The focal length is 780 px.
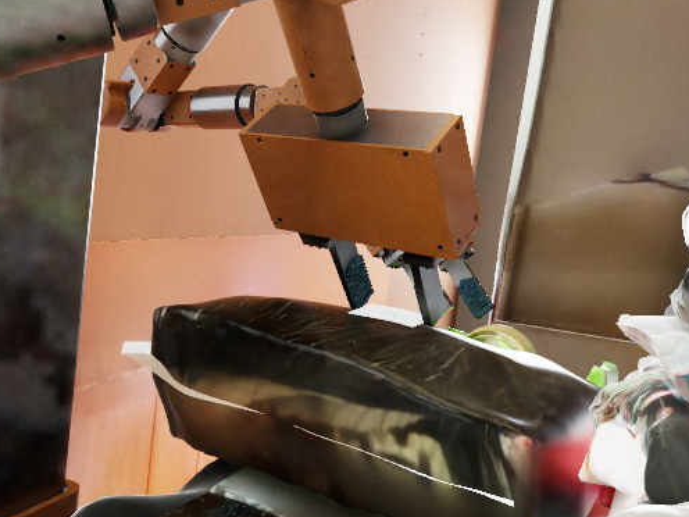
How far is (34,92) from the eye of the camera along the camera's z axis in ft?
1.78

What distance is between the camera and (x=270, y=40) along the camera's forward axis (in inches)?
65.39

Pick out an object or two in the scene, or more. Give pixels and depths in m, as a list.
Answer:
- small white label (375, 313): 0.621 m

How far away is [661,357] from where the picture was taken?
352 mm

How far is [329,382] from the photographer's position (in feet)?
1.84

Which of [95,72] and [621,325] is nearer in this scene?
[621,325]

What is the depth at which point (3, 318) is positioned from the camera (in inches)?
21.67

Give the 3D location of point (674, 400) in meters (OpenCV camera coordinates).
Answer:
(0.162, 0.070, 0.388)

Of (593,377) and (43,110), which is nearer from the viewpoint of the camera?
(43,110)

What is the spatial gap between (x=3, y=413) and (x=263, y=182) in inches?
9.88

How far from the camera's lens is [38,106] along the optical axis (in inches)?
21.60

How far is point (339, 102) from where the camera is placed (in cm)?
49.4

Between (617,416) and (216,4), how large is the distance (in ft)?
1.04

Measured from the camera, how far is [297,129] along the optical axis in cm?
53.5

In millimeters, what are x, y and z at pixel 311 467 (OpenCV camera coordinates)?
(-24, 153, 576)

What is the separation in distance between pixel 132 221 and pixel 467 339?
0.85 meters
